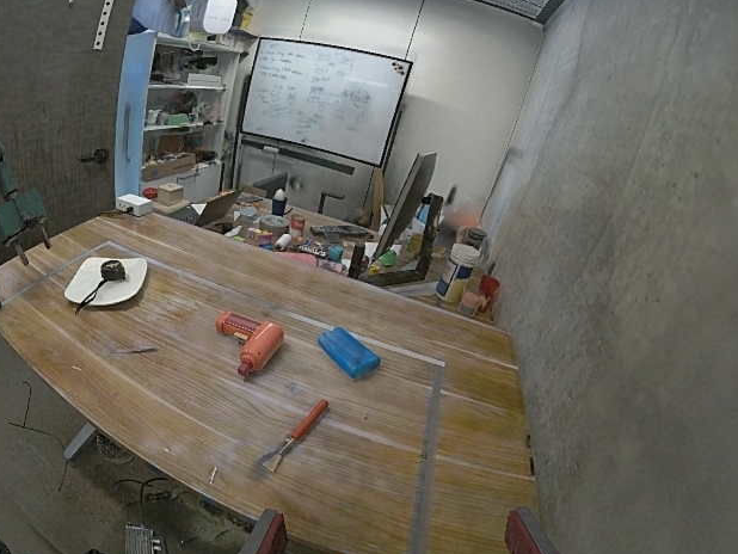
| lateral correction for the point at (637, 509) | right |
| forward distance from the fingertips along the gripper's pointing direction to the point at (637, 509) (cm) | 17.3 |
| the point at (637, 509) up/down offset (gripper frame) (cm; use signs: + is down) | 18.0 |
